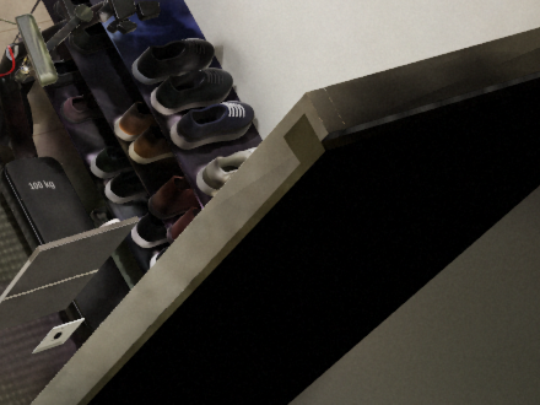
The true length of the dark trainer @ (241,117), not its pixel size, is 0.24 meters.
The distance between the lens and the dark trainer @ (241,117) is 5.06 meters.
